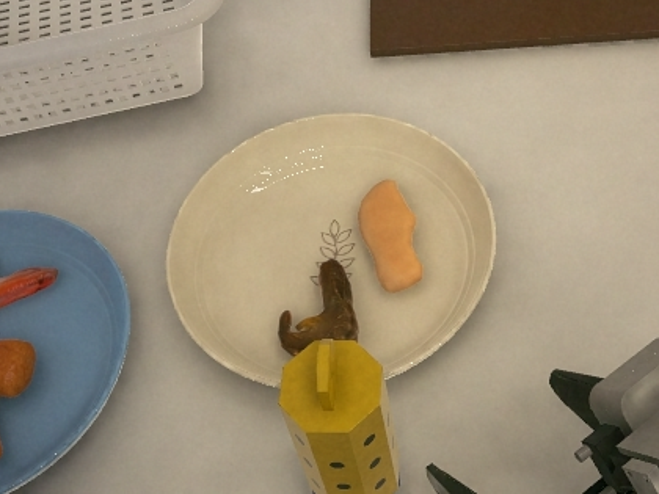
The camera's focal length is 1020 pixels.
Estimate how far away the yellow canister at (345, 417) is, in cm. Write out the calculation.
True size: about 4.9 cm
Edge pixels: (288, 429), (390, 409)
Apparent size = sqrt((390 - 288)^2 + (429 - 409)^2) = 104 px
Distance = focal length * true size / apparent size = 1020 * 4.9 / 104 = 48.1 cm
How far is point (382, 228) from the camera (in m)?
0.636
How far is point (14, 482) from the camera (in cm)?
53.6
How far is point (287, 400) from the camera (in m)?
0.459
